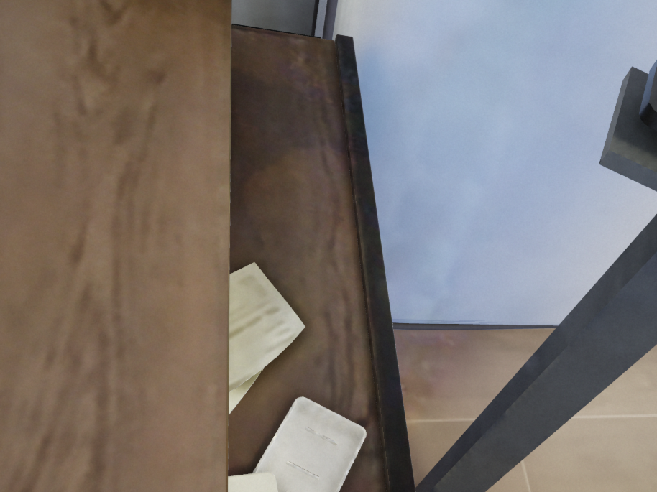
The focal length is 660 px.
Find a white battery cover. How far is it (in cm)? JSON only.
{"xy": [318, 447], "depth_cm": 40.8}
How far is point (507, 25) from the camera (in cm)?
76.4
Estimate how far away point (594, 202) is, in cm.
103.2
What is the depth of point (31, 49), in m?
0.36
